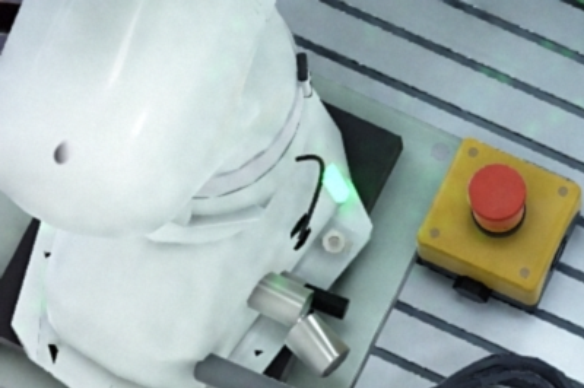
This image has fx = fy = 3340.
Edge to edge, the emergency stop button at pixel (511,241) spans 0.08 m.
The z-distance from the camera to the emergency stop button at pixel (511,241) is 1.88 m.
